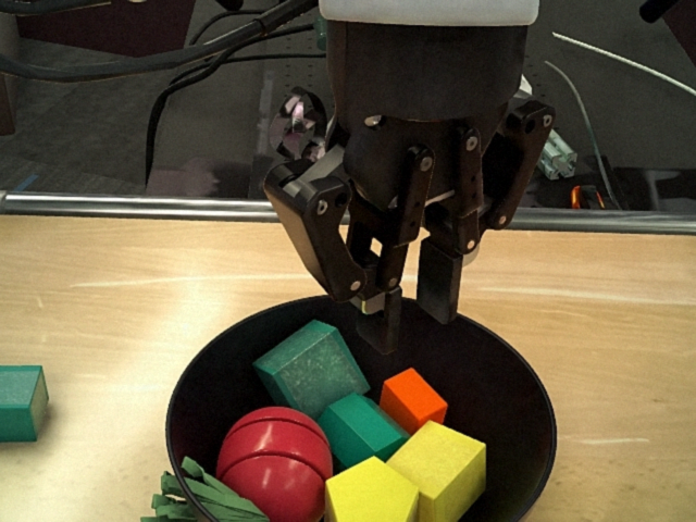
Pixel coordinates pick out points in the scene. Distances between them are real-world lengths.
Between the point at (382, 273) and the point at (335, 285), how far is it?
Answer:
Around 1.0 inches
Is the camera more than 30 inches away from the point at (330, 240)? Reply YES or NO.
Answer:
NO
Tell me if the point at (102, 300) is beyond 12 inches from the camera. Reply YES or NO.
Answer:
YES
